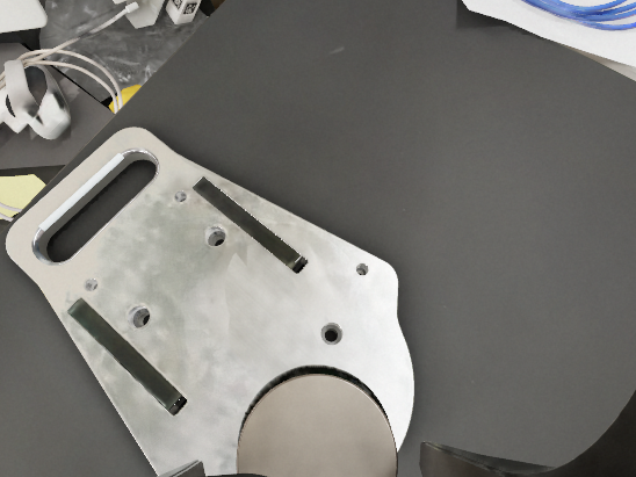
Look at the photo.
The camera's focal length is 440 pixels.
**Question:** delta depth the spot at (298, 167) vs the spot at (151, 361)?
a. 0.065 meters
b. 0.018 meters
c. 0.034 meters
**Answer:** a

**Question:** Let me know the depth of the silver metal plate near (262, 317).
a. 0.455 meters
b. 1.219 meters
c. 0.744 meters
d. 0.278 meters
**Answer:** d

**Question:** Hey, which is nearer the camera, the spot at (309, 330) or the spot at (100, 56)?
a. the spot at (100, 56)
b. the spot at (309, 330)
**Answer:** b

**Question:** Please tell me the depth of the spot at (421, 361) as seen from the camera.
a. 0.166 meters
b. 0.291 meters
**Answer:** b

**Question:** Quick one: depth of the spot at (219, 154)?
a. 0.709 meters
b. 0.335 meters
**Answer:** b

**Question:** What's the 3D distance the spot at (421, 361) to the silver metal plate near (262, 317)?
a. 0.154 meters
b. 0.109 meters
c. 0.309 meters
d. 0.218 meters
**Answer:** b

